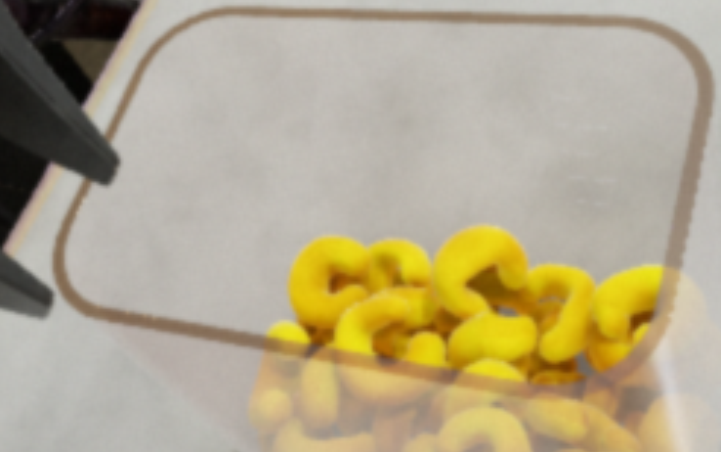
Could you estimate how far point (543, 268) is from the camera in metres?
0.41

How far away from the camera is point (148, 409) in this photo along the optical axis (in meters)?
0.46

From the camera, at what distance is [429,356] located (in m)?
0.39

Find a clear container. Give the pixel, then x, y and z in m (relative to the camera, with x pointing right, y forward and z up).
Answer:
(364, 121), at (0.001, 0.370, 0.032)

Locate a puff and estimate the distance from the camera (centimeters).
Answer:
(318,265), 41.8 centimeters

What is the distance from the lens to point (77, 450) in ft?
1.52

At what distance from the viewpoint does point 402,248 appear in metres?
0.42
